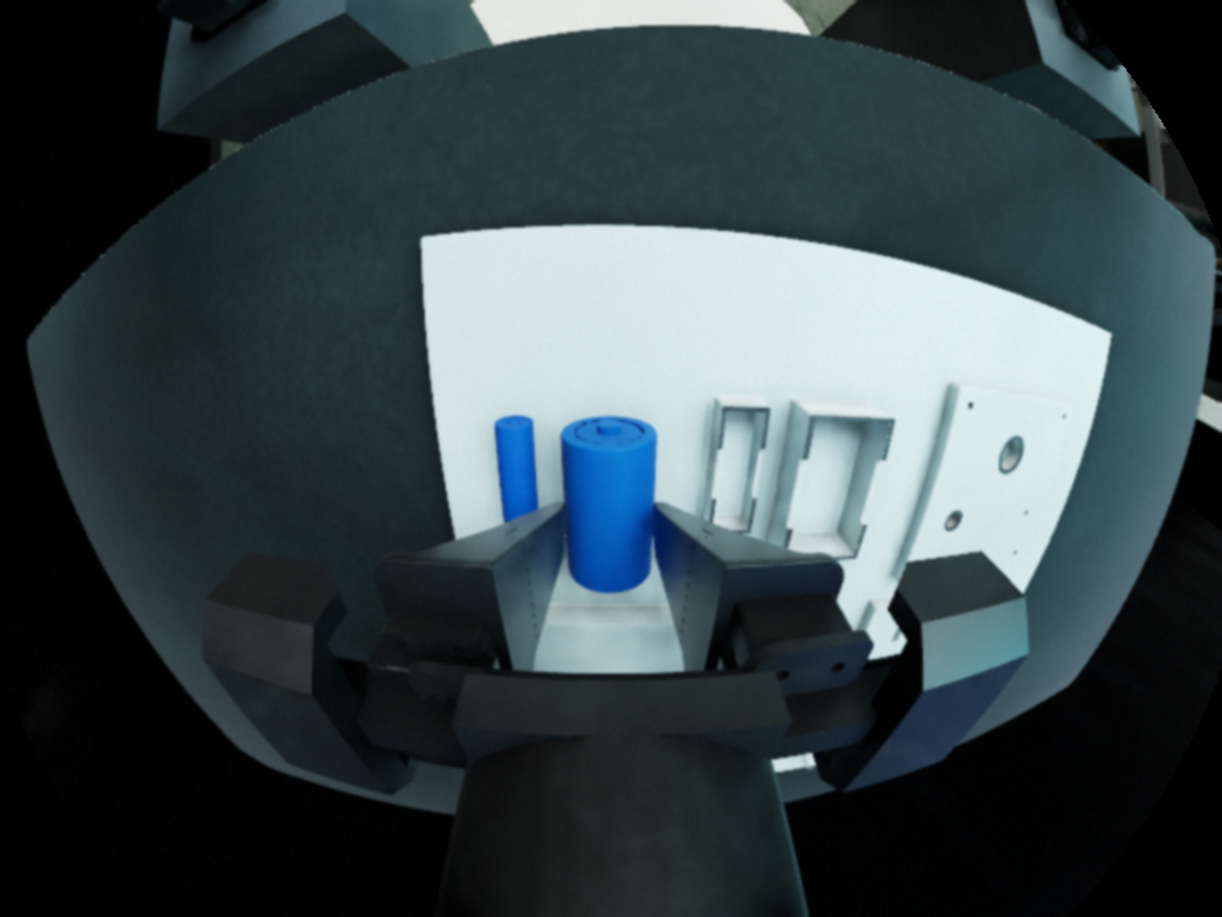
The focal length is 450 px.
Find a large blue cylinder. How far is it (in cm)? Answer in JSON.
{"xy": [610, 483], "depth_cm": 14.0}
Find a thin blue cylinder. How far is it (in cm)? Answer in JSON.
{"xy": [508, 454], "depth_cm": 16.0}
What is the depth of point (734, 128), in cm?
12.8
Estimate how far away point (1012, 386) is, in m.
0.16
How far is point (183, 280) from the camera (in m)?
0.14
